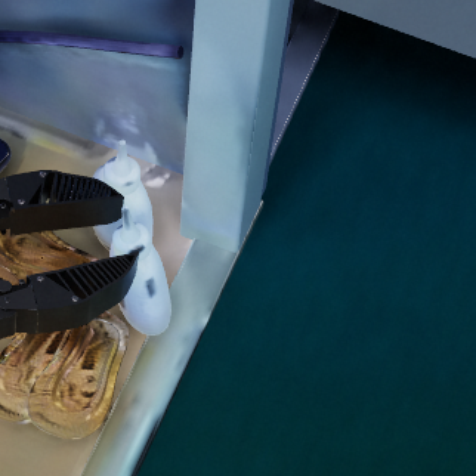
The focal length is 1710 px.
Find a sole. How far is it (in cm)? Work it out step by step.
Location: (102, 349)
Endpoints: (53, 360), (113, 390)
Apparent size = sqrt((113 - 53)^2 + (390 - 360)^2) = 67 px
Actual size ≈ 3.9 cm
Depth = focal length * actual size / apparent size = 1710 * 3.9 / 67 = 99.5 cm
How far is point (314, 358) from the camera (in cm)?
102.1
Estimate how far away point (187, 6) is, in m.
0.924
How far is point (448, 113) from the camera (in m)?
1.110
